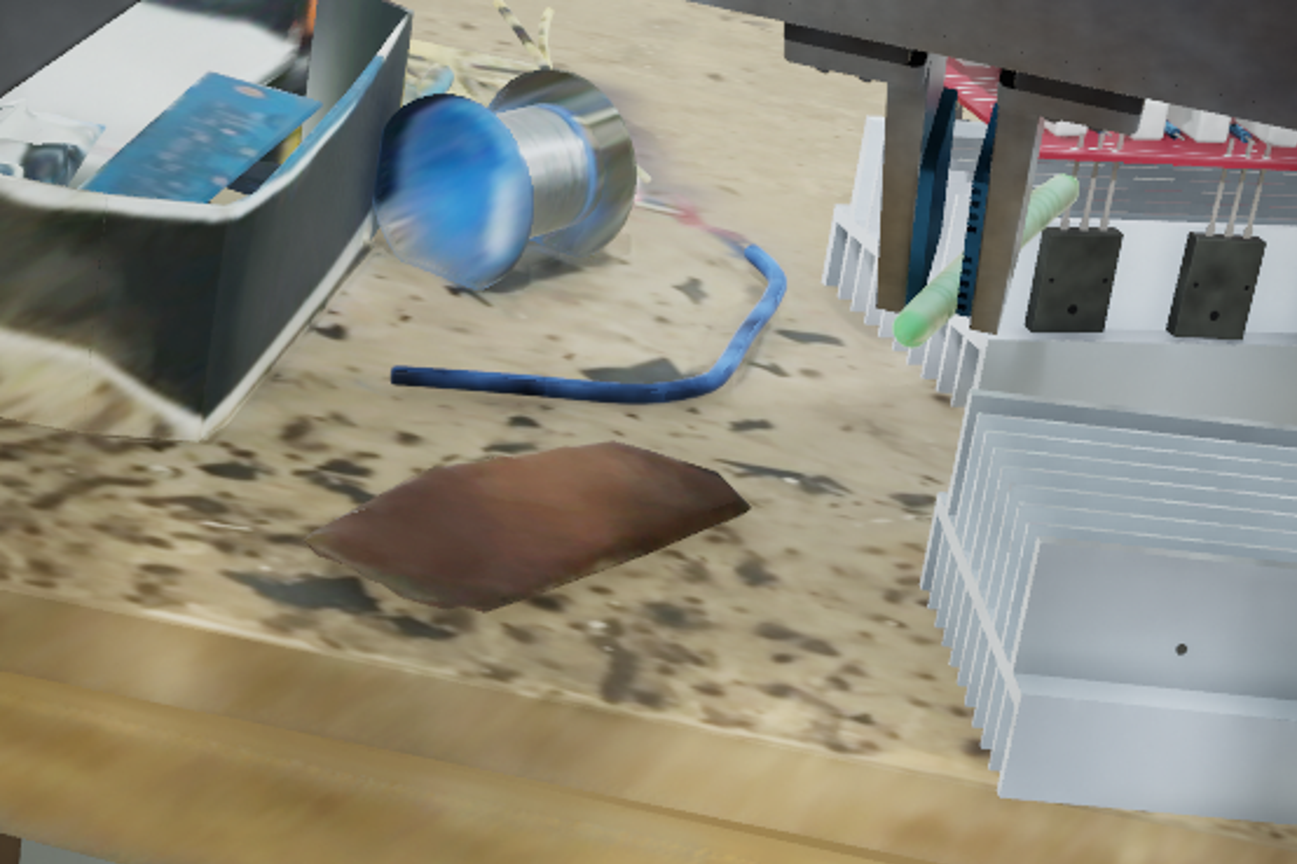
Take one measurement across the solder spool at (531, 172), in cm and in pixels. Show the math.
True span: about 7.1 cm
Edge pixels: (374, 212), (634, 147)
Apparent span = sqrt((634 - 374)^2 + (212 - 147)^2) = 268 px
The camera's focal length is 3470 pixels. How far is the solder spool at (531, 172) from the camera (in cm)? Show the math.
Depth = focal length * true span / apparent span = 3470 * 7.1 / 268 = 91.9 cm
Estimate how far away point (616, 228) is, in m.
0.934
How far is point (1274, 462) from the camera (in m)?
0.736
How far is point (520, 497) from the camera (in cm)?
76.7
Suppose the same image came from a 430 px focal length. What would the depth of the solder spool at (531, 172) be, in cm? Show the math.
Depth = focal length * true span / apparent span = 430 * 7.1 / 268 = 11.4 cm
